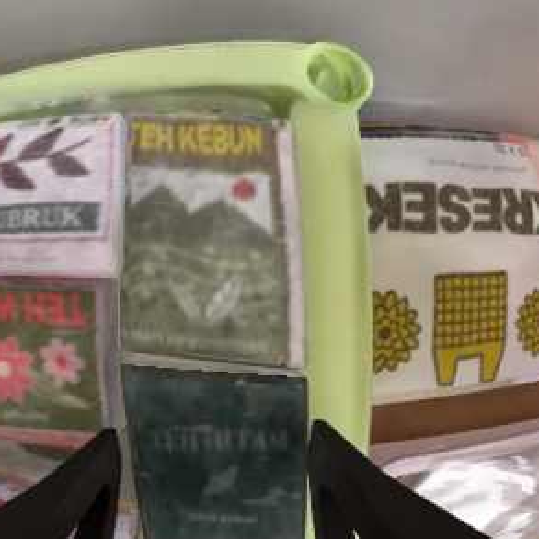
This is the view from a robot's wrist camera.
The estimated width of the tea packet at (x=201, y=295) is 4.9 cm.
